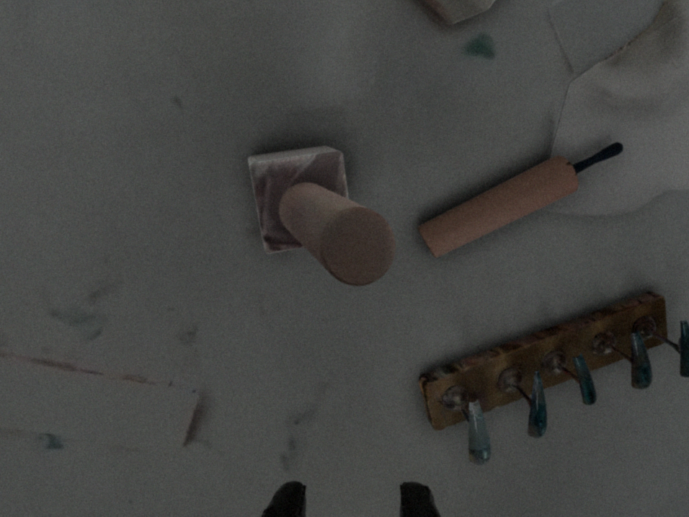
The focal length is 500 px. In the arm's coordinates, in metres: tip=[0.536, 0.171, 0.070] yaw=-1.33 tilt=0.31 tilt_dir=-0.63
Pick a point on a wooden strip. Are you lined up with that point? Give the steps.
Wooden strip: at (507, 374)
Spot straight below the gripper: (296, 312)
Error right in the picture ≈ 0.084 m
Error up in the picture ≈ -0.030 m
Picture right, in the arm's axes = (cos(yaw), sin(yaw)) = (cos(-1.33), sin(-1.33)) = (0.238, -0.971)
Picture up, in the arm's axes = (-sin(yaw), cos(yaw)) = (0.971, 0.238)
Move = error right · picture right + error up · picture up = 0.084 · (0.238, -0.971) + (-0.030) · (0.971, 0.238) = (-0.009, -0.089) m
New position = tip + move = (0.536, 0.171) + (-0.009, -0.089) = (0.527, 0.082) m
Distance to move = √((-0.009)² + (-0.089)²) = 0.089 m
Lined up (within 0.02 m)? 0.089 ≥ 0.02, so no
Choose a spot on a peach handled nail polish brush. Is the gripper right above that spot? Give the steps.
Peach handled nail polish brush: at (477, 215)
Spot straight below the gripper: (296, 312)
Error right in the picture ≈ 0.064 m
Error up in the picture ≈ 0.037 m
Picture right, in the arm's axes = (cos(yaw), sin(yaw)) = (cos(-1.33), sin(-1.33)) = (0.238, -0.971)
Picture up, in the arm's axes = (-sin(yaw), cos(yaw)) = (0.971, 0.238)
Move = error right · picture right + error up · picture up = 0.064 · (0.238, -0.971) + 0.037 · (0.971, 0.238) = (0.051, -0.053) m
New position = tip + move = (0.536, 0.171) + (0.051, -0.053) = (0.587, 0.118) m
Distance to move = √(0.051² + (-0.053)²) = 0.074 m
Lined up (within 0.02 m)? 0.074 ≥ 0.02, so no
